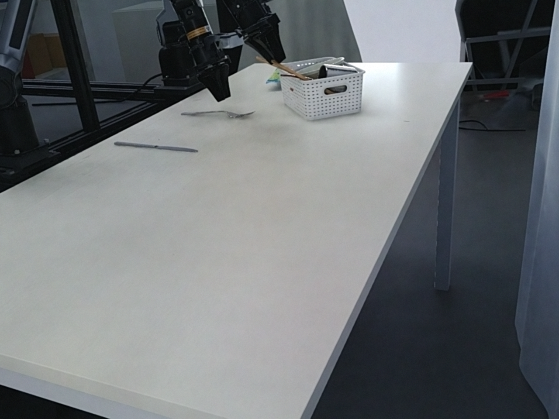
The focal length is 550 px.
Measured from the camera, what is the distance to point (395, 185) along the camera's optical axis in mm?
857

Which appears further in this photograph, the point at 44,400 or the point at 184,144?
the point at 44,400

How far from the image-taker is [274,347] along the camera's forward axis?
539mm

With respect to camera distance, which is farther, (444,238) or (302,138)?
(444,238)

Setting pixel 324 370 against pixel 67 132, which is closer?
pixel 324 370

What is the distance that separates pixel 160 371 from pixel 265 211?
34.2cm

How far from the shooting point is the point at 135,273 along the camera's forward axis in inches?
27.11

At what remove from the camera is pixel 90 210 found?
877 millimetres

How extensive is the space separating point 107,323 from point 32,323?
9.0cm

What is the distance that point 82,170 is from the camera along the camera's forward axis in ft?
3.436

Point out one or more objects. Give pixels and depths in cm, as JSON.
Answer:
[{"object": "metal table knife", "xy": [183, 149], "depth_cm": 110.1}, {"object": "white basket", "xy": [326, 111], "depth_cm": 120.0}]

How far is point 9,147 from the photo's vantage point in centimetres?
102.6

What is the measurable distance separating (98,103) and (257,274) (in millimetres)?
1132

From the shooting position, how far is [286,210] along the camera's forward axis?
2.664 ft

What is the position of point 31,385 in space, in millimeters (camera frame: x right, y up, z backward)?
(-273, -194, -600)

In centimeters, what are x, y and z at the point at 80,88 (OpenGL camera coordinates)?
(-48.0, 29.1, -131.5)

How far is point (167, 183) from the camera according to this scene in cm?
95.0

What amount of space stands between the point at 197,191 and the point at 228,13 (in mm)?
1535
